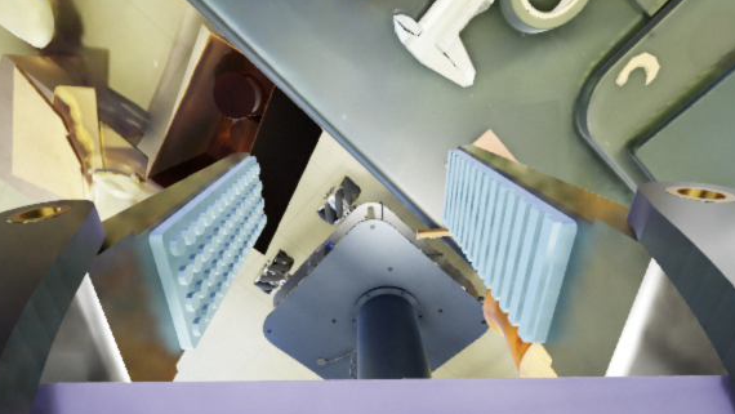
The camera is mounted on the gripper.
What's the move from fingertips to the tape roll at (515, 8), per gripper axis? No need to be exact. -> Right by 12 cm, then up by 7 cm, then forward by 19 cm
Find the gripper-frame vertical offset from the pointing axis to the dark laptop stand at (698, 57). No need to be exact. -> Up by 4 cm
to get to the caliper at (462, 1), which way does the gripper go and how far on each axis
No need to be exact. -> Right by 8 cm, then up by 8 cm, then forward by 21 cm
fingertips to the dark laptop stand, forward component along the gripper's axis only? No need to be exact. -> 19 cm
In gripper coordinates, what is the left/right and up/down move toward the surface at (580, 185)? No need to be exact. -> Right by 21 cm, then down by 5 cm
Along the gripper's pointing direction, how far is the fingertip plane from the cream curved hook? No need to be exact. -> 19 cm
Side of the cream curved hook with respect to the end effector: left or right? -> Right
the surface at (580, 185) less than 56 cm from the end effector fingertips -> Yes
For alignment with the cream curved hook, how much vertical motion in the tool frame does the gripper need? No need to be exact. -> Up by 4 cm
